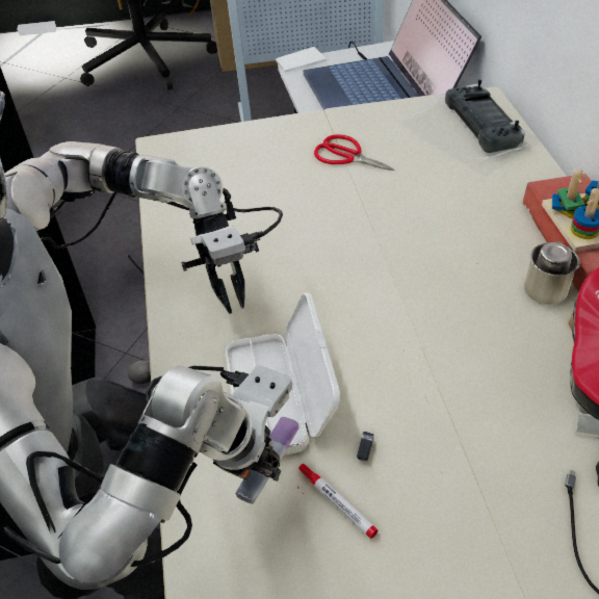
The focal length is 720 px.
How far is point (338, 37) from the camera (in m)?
2.416
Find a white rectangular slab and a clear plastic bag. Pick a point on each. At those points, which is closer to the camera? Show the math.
White rectangular slab: pixel (301, 56), depth: about 204.9 cm
Clear plastic bag: pixel (462, 142), depth: about 145.6 cm
Depths: 145.6 < 204.9
Closer to the camera: clear plastic bag
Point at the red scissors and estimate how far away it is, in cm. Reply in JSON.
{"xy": [385, 166], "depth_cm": 139.8}
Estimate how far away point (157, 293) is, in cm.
116.6
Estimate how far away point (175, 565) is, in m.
0.849
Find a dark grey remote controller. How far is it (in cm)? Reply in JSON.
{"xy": [475, 99], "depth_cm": 151.7}
